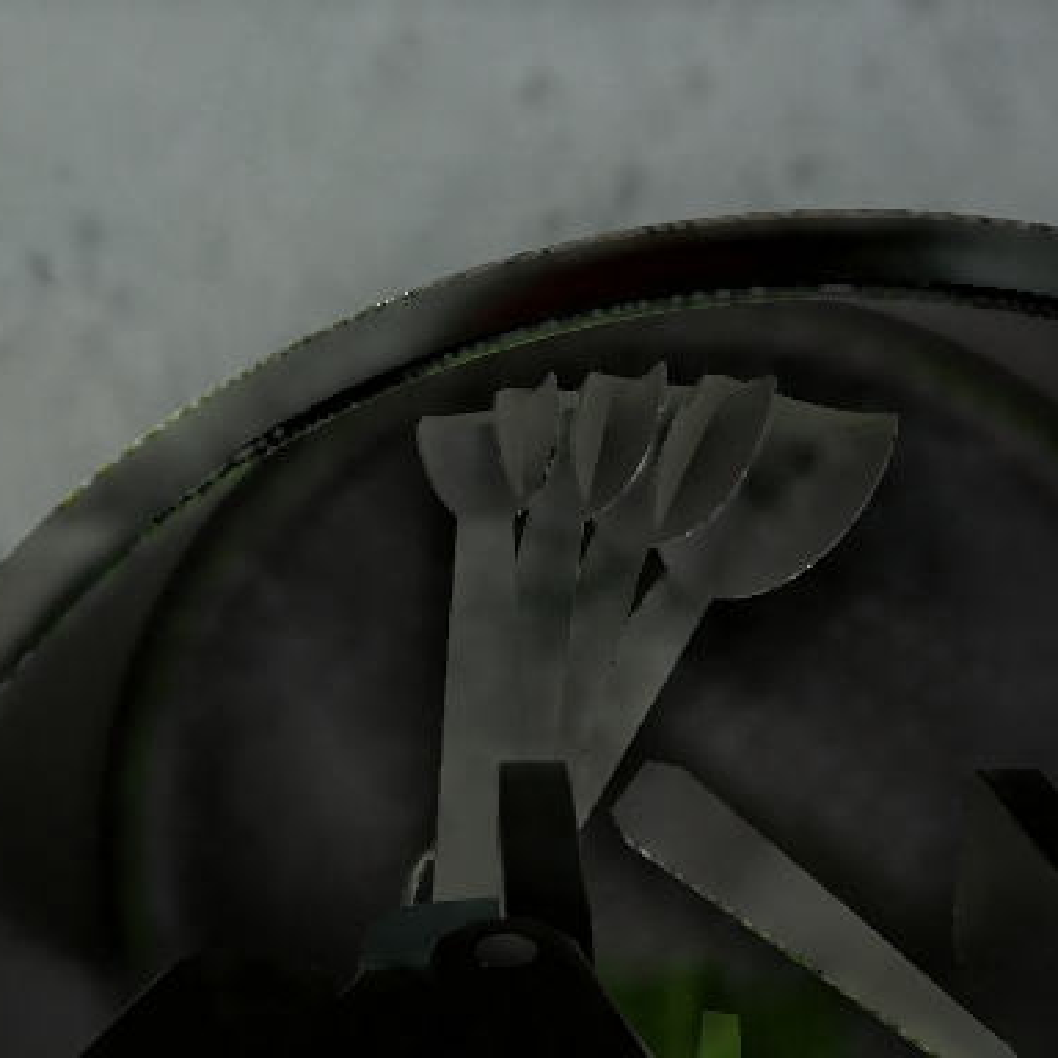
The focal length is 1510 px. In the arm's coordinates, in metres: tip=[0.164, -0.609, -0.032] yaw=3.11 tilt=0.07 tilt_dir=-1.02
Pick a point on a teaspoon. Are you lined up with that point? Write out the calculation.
Teaspoon: at (648, 822)
Where the gripper would land: (696, 701)
Error right in the image ≈ -0.007 m
Error up in the image ≈ -0.015 m
Image right, in the arm's axes = (cos(yaw), sin(yaw)) = (cos(3.11), sin(3.11)) = (-1.000, 0.032)
Image up, in the arm's axes = (-sin(yaw), cos(yaw)) = (-0.032, -1.000)
Move = error right · image right + error up · image up = -0.007 · (-1.000, 0.032) + (-0.015) · (-0.032, -1.000) = (0.007, 0.015) m
New position = tip + move = (0.164, -0.609) + (0.007, 0.015) = (0.171, -0.594) m
Length of the move = √(0.007² + 0.015²) = 0.017 m
Lined up (within 0.02 m)? 0.017 < 0.02, so yes
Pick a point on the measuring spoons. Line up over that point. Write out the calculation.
Measuring spoons: at (593, 676)
Where the gripper would land: (696, 701)
Error right in the image ≈ -0.014 m
Error up in the image ≈ 0.006 m
Image right, in the arm's axes = (cos(yaw), sin(yaw)) = (cos(3.11), sin(3.11)) = (-1.000, 0.032)
Image up, in the arm's axes = (-sin(yaw), cos(yaw)) = (-0.032, -1.000)
Move = error right · image right + error up · image up = -0.014 · (-1.000, 0.032) + 0.006 · (-0.032, -1.000) = (0.014, -0.006) m
New position = tip + move = (0.164, -0.609) + (0.014, -0.006) = (0.178, -0.615) m
Length of the move = √(0.014² + (-0.006)²) = 0.015 m
Lined up before the move (within 0.02 m)? 0.015 < 0.02, so yes
